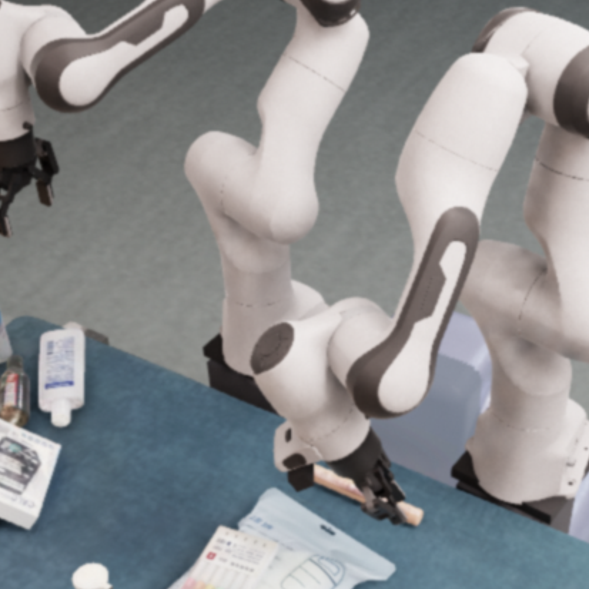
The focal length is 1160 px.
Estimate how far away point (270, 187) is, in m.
1.686
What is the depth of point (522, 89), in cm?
128.6
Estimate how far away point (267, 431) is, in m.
1.874
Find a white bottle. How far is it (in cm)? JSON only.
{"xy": [62, 372], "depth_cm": 194.3}
